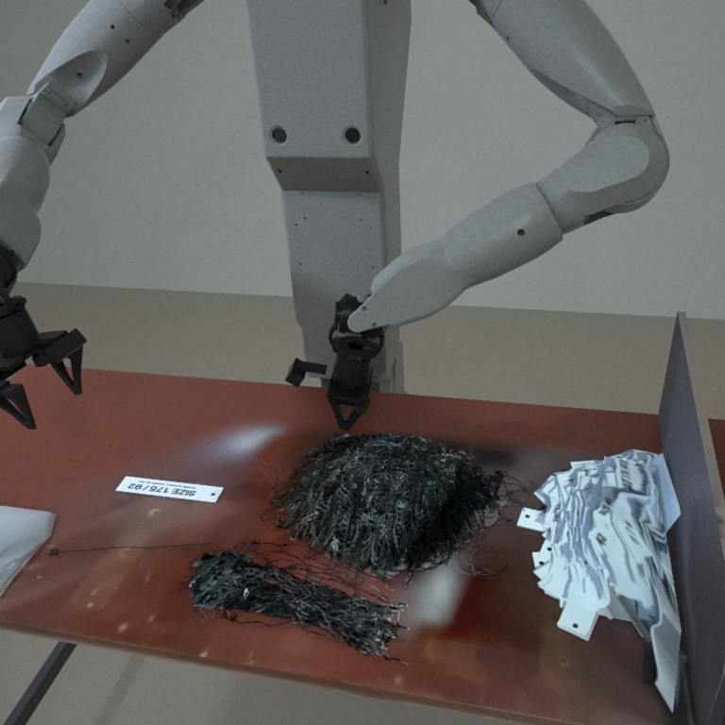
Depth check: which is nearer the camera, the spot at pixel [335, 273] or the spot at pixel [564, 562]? The spot at pixel [564, 562].
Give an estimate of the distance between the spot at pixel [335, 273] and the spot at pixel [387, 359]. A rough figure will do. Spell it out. Eight inches.
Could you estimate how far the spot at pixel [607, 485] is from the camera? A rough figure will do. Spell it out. Forty-two inches.
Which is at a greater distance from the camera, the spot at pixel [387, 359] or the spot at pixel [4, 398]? The spot at pixel [387, 359].
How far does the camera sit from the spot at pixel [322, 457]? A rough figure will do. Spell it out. Forty-seven inches.
